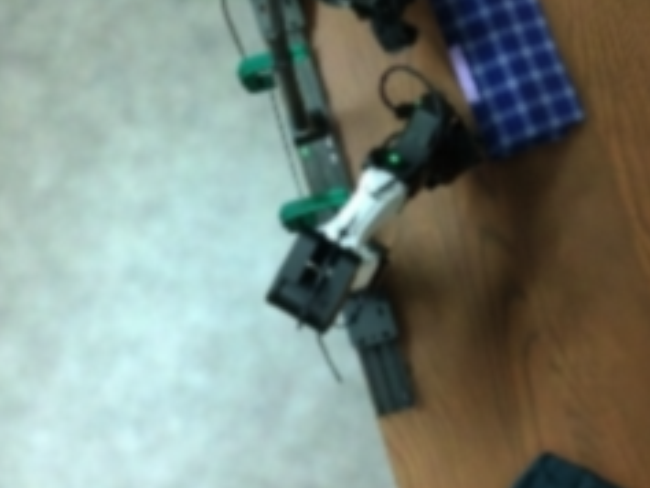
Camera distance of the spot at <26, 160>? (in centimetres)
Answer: 467
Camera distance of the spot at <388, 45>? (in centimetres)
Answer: 377
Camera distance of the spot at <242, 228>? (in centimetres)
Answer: 462
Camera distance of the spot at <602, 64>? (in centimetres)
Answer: 387
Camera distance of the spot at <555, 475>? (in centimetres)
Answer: 374
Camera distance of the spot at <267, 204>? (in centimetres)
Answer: 462
